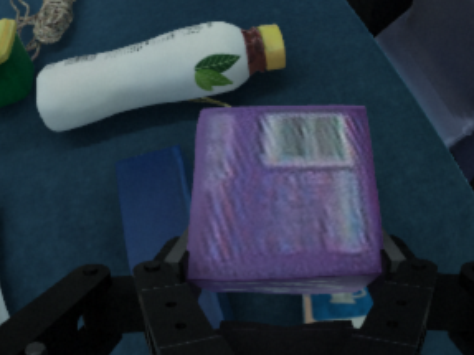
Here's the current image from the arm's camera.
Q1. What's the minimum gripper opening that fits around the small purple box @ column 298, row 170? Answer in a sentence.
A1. The small purple box @ column 298, row 170 measures 66 mm across.

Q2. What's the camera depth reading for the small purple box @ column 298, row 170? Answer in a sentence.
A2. The distance from the camera to the small purple box @ column 298, row 170 is 136 mm.

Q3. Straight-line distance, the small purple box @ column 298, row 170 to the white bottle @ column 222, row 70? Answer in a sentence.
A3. The small purple box @ column 298, row 170 and the white bottle @ column 222, row 70 are 183 mm apart.

